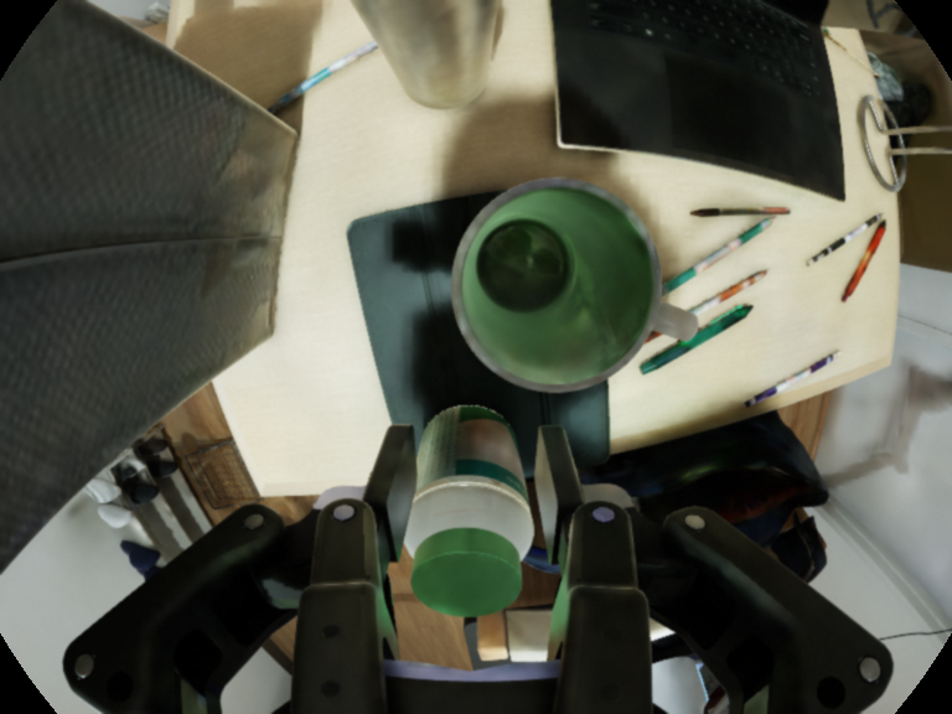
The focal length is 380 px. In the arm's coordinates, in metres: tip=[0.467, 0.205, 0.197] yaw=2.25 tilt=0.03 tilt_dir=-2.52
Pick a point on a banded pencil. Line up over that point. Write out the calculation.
Banded pencil: pixel (337, 63)
Spot straight below the gripper: (474, 323)
Offset right in the image ≈ -0.114 m
Offset up in the image ≈ 0.225 m
Image right, in the arm's axes = (cos(yaw), sin(yaw)) = (cos(2.25), sin(2.25)) = (-0.628, 0.778)
Image up, in the arm's axes = (-sin(yaw), cos(yaw)) = (-0.778, -0.628)
Move = offset right × image right + offset up × image up = -0.114 × (-0.628, 0.778) + 0.225 × (-0.778, -0.628) = (-0.103, -0.230) m
Goal = tip + move = (0.467, 0.205) + (-0.103, -0.230) = (0.364, -0.025) m
Length of the move = √((-0.103)² + (-0.230)²) = 0.252 m
Already lined up (within 0.02 m)? 0.252 ≥ 0.02, so no
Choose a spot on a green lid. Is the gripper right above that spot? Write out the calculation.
Green lid: pixel (475, 564)
Spot straight below the gripper: (474, 323)
Offset right in the image ≈ 0.001 m
Offset up in the image ≈ -0.085 m
Image right, in the arm's axes = (cos(yaw), sin(yaw)) = (cos(2.25), sin(2.25)) = (-0.628, 0.778)
Image up, in the arm's axes = (-sin(yaw), cos(yaw)) = (-0.778, -0.628)
Move = offset right × image right + offset up × image up = 0.001 × (-0.628, 0.778) + (-0.085) × (-0.778, -0.628) = (0.066, 0.054) m
Goal = tip + move = (0.467, 0.205) + (0.066, 0.054) = (0.533, 0.259) m
Length of the move = √(0.066² + 0.054²) = 0.085 m
Lined up (within 0.02 m)? 0.085 ≥ 0.02, so no
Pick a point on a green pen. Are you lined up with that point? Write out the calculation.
Green pen: pixel (743, 314)
Spot straight below the gripper: (474, 323)
Offset right in the image ≈ 0.252 m
Offset up in the image ≈ 0.013 m
Image right, in the arm's axes = (cos(yaw), sin(yaw)) = (cos(2.25), sin(2.25)) = (-0.628, 0.778)
Image up, in the arm's axes = (-sin(yaw), cos(yaw)) = (-0.778, -0.628)
Move = offset right × image right + offset up × image up = 0.252 × (-0.628, 0.778) + 0.013 × (-0.778, -0.628) = (-0.168, 0.188) m
Goal = tip + move = (0.467, 0.205) + (-0.168, 0.188) = (0.299, 0.393) m
Length of the move = √((-0.168)² + 0.188²) = 0.252 m
Lined up (within 0.02 m)? 0.252 ≥ 0.02, so no
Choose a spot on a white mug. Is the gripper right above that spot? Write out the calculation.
White mug: pixel (588, 275)
Spot straight below the gripper: (474, 323)
Offset right in the image ≈ 0.071 m
Offset up in the image ≈ 0.044 m
Image right, in the arm's axes = (cos(yaw), sin(yaw)) = (cos(2.25), sin(2.25)) = (-0.628, 0.778)
Image up, in the arm's axes = (-sin(yaw), cos(yaw)) = (-0.778, -0.628)
Move = offset right × image right + offset up × image up = 0.071 × (-0.628, 0.778) + 0.044 × (-0.778, -0.628) = (-0.079, 0.028) m
Goal = tip + move = (0.467, 0.205) + (-0.079, 0.028) = (0.388, 0.233) m
Length of the move = √((-0.079)² + 0.028²) = 0.084 m
Lined up (within 0.02 m)? 0.084 ≥ 0.02, so no
